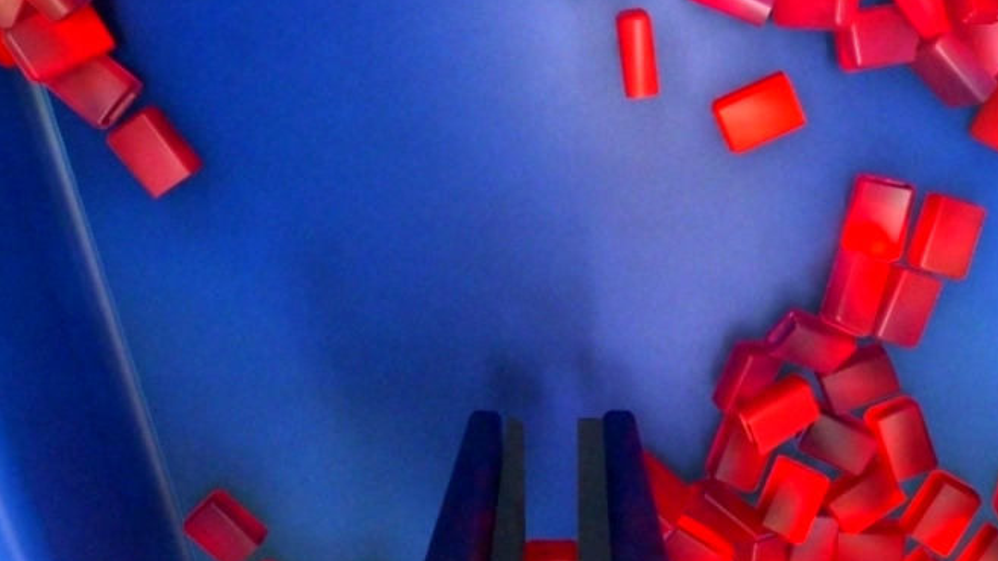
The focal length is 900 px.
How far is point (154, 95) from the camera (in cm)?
12.8
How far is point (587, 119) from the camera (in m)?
0.129
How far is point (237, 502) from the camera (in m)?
0.147
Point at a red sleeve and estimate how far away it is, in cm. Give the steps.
Pixel: (784, 414)
Endpoints: (746, 434), (812, 390)
Size in the image = √((812 - 746)² + (434 - 390)²) = 79 px
Actual size ≈ 1.2 cm
Distance from the camera = focal length · actual size / size in the image = 900 · 1.2 / 79 = 13.7 cm
